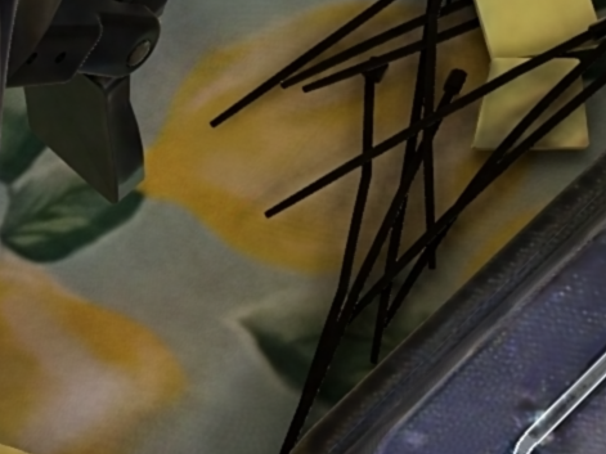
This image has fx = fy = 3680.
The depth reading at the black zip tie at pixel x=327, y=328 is 30.4 inches.
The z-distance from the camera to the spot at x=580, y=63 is 31.3 inches.
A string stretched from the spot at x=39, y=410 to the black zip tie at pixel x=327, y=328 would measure 2.5 inches.
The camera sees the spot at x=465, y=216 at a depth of 31.0 inches.
